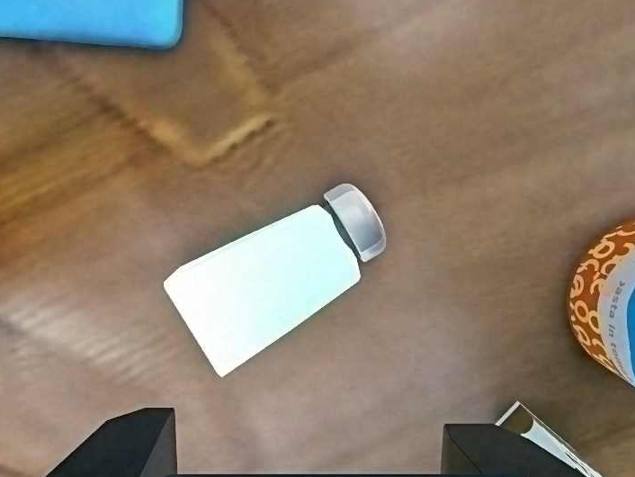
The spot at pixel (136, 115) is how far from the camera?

20.5 centimeters

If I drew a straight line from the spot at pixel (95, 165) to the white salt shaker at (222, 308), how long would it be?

7.5 centimeters

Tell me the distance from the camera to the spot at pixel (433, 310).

22.2 centimeters

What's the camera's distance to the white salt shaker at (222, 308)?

18.4 centimeters

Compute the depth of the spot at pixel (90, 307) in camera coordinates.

21.7 centimeters

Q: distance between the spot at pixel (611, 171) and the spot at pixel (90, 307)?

20.2 centimeters

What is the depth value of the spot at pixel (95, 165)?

20.8 centimeters

